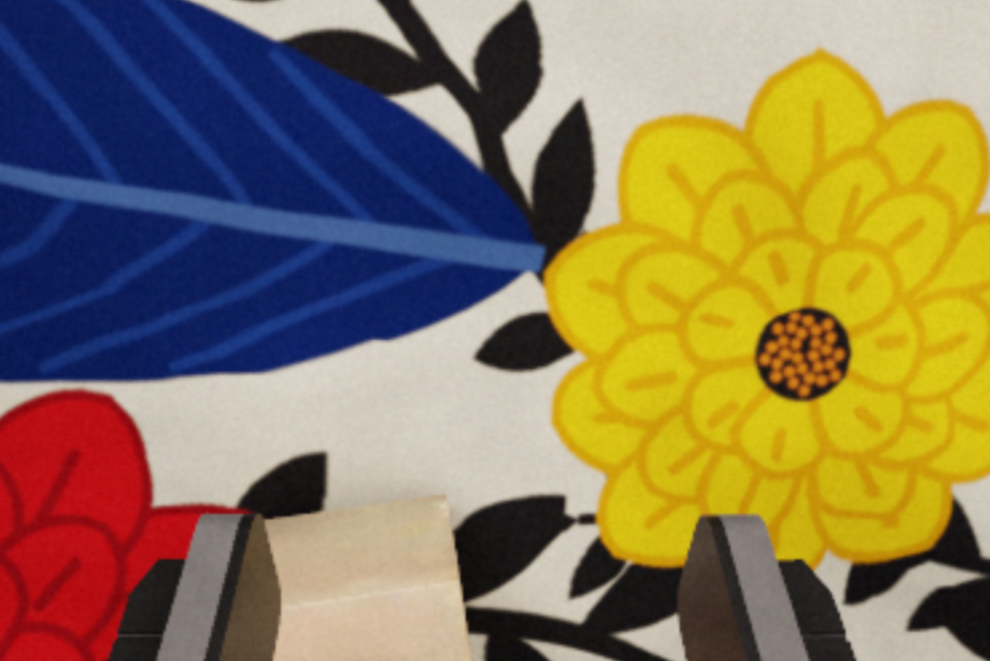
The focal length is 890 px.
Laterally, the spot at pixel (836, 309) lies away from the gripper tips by 3.6 in right.
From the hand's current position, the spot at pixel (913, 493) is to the right.
